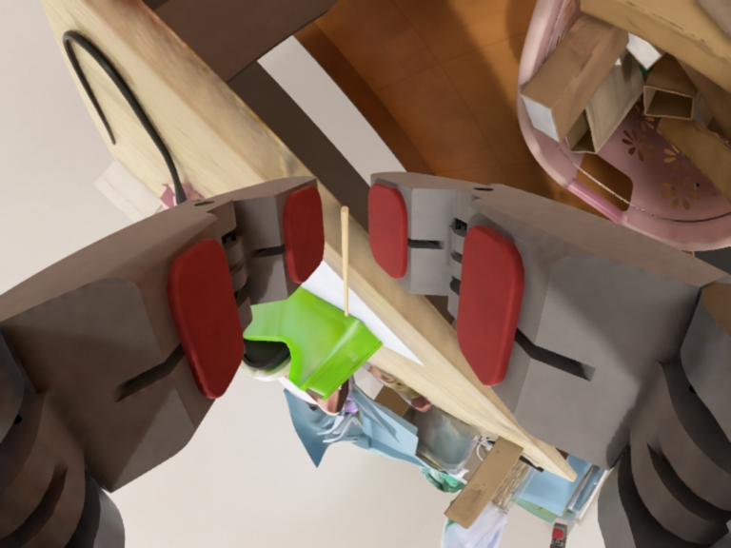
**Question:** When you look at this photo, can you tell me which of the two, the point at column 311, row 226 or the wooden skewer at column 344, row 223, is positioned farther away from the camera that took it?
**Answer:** The wooden skewer at column 344, row 223

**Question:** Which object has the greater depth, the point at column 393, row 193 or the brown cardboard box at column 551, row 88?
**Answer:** The brown cardboard box at column 551, row 88

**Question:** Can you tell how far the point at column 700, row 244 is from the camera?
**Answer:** 0.298 metres

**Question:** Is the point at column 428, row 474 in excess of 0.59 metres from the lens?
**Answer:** Yes

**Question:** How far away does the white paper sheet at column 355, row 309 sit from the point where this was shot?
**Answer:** 0.281 metres

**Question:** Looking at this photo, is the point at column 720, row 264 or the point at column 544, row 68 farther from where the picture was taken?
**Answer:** The point at column 720, row 264

